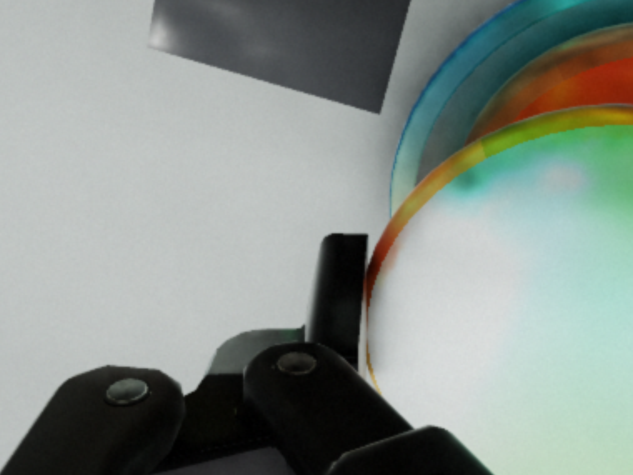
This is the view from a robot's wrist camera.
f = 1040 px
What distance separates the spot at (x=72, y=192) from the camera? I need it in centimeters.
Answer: The depth is 21.8cm.
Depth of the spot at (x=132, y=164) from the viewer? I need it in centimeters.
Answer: Around 21.3cm.
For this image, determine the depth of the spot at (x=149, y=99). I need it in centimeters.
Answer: The camera is 20.6cm from the spot at (x=149, y=99).
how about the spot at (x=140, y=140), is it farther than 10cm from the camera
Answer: yes
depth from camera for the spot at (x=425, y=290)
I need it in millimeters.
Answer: Roughly 150mm.
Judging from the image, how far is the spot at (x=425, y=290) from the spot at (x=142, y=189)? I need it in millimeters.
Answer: Just about 86mm.
